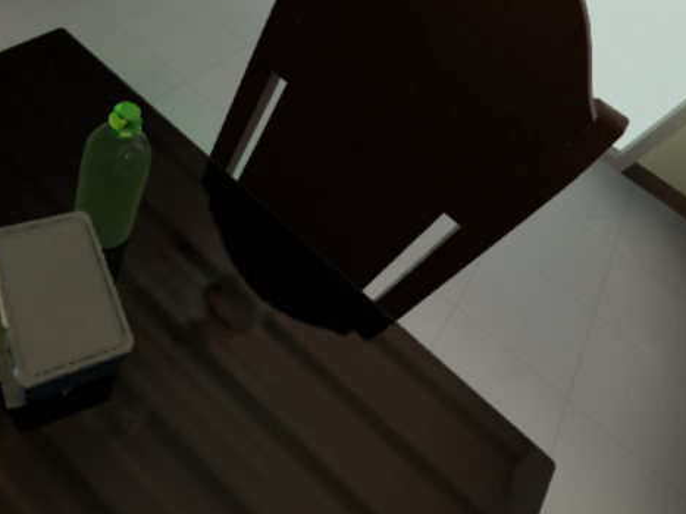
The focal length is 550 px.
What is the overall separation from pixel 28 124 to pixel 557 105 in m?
0.674

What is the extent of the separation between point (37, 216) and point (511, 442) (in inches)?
25.80

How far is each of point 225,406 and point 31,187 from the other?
1.191 feet

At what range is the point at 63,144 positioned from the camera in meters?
0.698

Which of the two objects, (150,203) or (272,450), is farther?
(150,203)

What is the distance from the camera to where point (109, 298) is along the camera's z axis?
0.550 metres

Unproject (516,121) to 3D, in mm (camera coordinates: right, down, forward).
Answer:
(201, -170, 704)

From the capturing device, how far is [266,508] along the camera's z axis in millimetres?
620

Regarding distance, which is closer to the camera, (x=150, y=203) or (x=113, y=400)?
(x=113, y=400)

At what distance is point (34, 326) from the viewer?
503mm

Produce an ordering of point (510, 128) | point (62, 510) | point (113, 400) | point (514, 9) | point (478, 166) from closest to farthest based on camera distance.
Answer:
point (62, 510)
point (113, 400)
point (514, 9)
point (510, 128)
point (478, 166)

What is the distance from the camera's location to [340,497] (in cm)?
66.4

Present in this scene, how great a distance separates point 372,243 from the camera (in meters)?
0.942

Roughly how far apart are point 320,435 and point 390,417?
0.315ft

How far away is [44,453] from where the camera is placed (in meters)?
0.537

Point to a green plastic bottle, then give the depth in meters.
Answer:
[103, 193], 0.557 meters

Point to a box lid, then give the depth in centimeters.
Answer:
(62, 279), 53.5 centimeters

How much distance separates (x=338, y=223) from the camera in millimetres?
957

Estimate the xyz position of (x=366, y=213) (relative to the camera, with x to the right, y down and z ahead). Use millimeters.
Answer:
(32, -77, 910)
